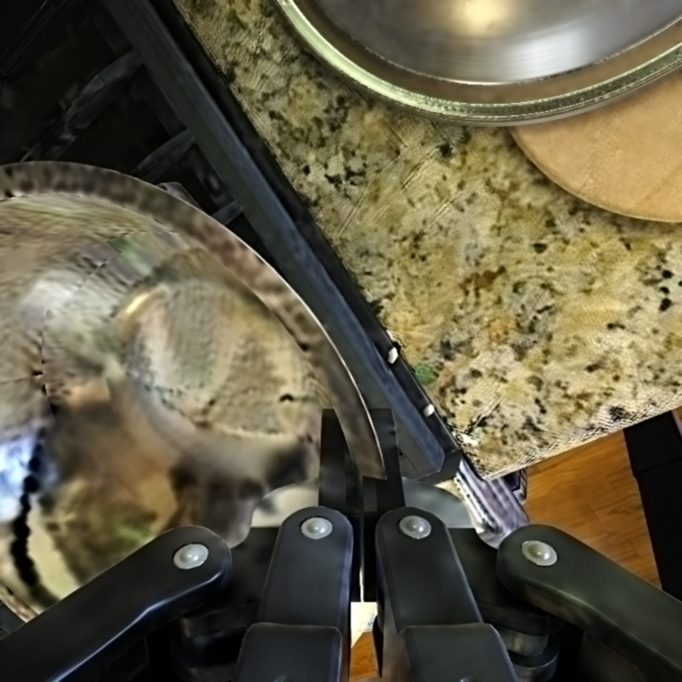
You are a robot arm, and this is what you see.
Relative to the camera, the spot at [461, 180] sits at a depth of 0.28 m.
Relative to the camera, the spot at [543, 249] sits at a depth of 0.28 m.
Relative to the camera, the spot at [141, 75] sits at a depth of 0.29 m.
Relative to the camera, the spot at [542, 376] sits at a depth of 0.30 m.
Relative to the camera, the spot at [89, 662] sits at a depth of 0.07 m.
